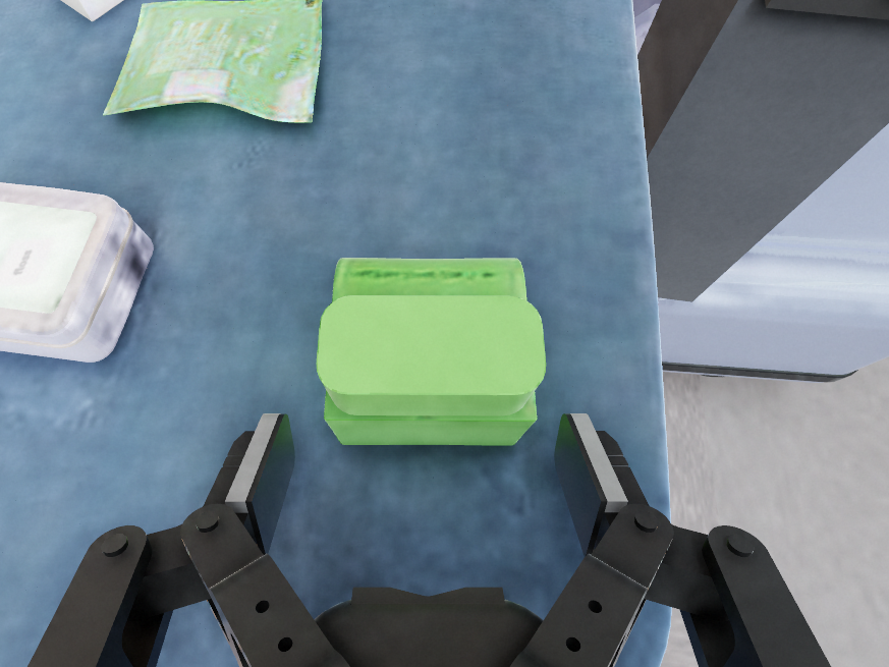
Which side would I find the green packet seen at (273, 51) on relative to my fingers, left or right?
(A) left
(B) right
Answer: A
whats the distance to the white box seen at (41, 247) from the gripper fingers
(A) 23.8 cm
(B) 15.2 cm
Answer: B
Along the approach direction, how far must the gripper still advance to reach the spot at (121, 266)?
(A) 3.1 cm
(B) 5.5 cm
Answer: B
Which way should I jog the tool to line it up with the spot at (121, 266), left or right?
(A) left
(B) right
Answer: A
